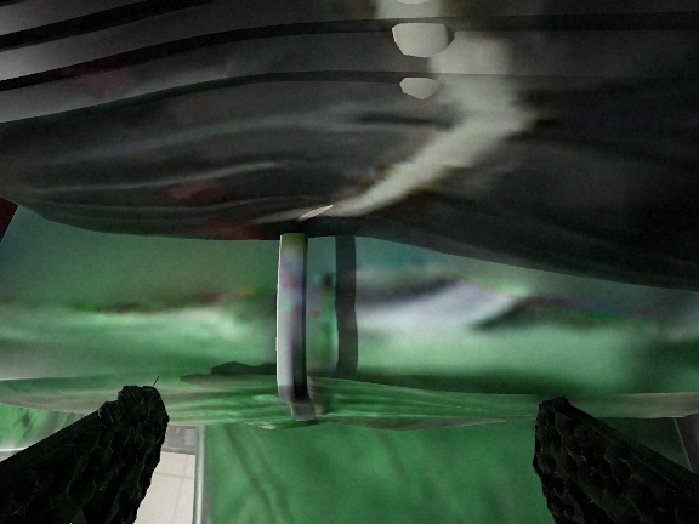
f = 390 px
**From the camera, how far is the surface at [687, 296] in cm? A rough figure will do. Leave out the unit.**
8

**Checking: how far is the surface at [244, 258] from my camera right now in cm? A rough figure will do. Leave out the unit.**
10

**Q: distance between the surface at [244, 258] and the surface at [197, 402] in cm? A rough figure will do. Leave out the unit.**
5

**distance camera the surface at [74, 277]
[cm] A rough figure will do. Leave out the unit.**
10

